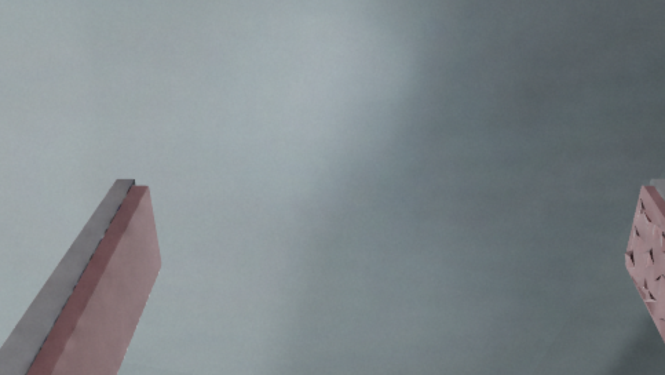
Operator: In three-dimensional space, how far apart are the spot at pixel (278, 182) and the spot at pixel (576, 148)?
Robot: 437mm
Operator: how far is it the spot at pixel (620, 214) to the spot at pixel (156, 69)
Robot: 707mm
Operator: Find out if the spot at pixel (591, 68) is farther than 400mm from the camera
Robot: yes
